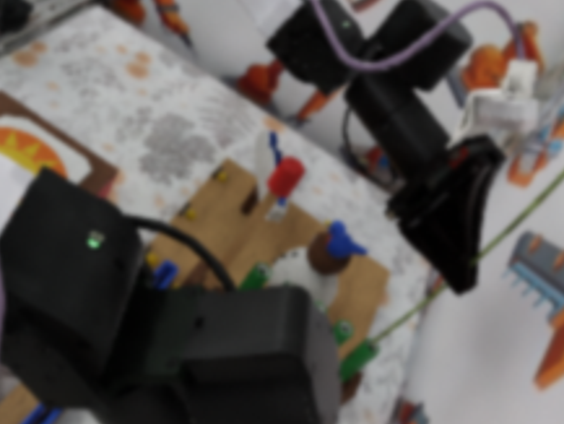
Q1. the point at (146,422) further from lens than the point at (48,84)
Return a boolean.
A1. false

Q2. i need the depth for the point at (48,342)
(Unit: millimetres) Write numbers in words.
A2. two hundred twenty-two millimetres

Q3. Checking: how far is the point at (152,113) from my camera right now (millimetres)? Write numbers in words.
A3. eight hundred eighty-seven millimetres

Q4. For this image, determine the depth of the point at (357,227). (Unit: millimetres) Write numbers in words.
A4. nine hundred forty-three millimetres

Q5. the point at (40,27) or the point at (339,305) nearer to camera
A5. the point at (339,305)

